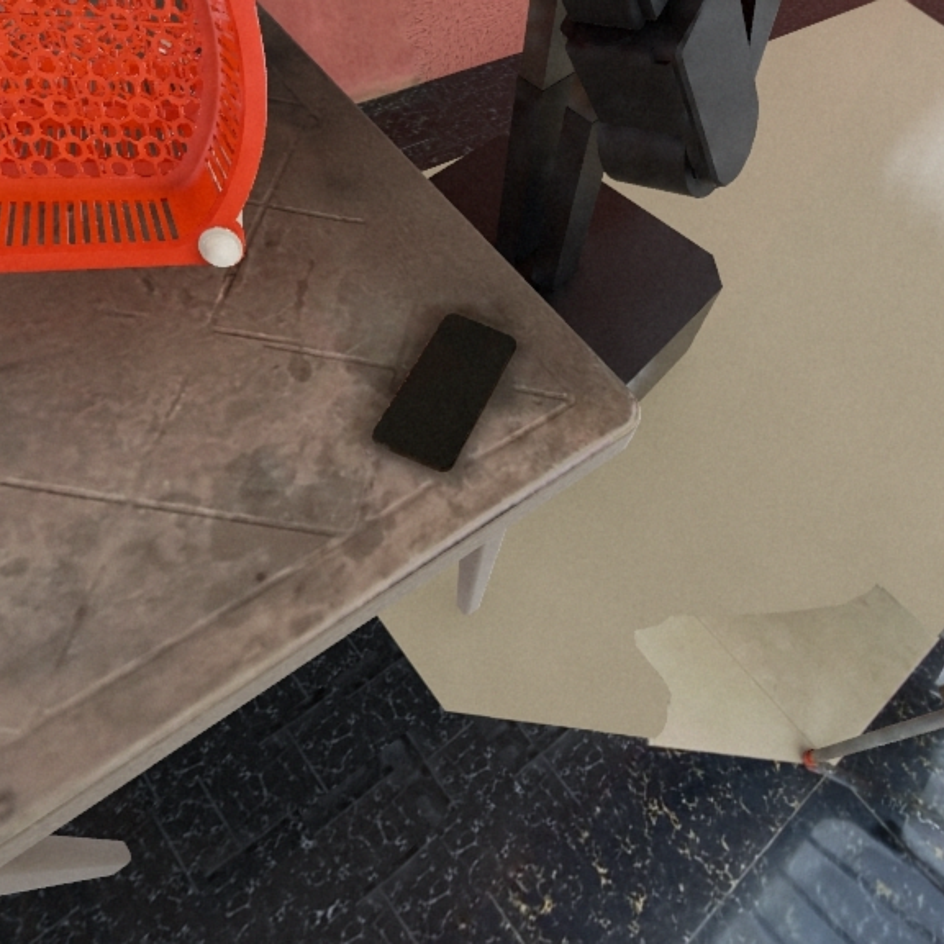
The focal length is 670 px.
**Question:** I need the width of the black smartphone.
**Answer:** 7.6 cm

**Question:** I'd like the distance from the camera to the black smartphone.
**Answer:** 63.0 cm

